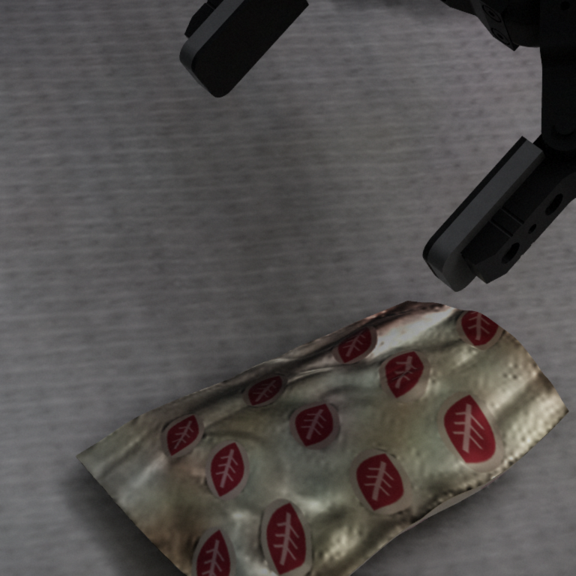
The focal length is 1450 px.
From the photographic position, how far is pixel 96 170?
1.924 feet

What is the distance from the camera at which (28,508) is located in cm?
47.4

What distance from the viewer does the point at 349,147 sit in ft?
2.00

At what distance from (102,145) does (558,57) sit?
0.28m

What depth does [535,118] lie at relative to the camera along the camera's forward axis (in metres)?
0.64

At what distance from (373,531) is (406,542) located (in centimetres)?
4.2

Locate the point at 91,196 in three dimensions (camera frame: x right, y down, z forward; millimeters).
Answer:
(-78, -36, 576)

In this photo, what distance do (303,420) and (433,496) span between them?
0.05 meters

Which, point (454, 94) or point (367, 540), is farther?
point (454, 94)

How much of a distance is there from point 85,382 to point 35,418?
0.91 inches

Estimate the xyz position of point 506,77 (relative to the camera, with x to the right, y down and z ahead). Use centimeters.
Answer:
(9.9, -9.5, 65.4)

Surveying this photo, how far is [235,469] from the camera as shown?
459 mm

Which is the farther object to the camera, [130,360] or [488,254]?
[130,360]

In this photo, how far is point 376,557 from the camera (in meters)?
0.47

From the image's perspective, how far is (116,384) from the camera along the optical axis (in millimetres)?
513

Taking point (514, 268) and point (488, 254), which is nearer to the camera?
point (488, 254)

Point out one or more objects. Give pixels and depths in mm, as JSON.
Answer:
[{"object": "foil snack packet", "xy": [347, 448], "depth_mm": 465}]

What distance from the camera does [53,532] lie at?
46.9 cm
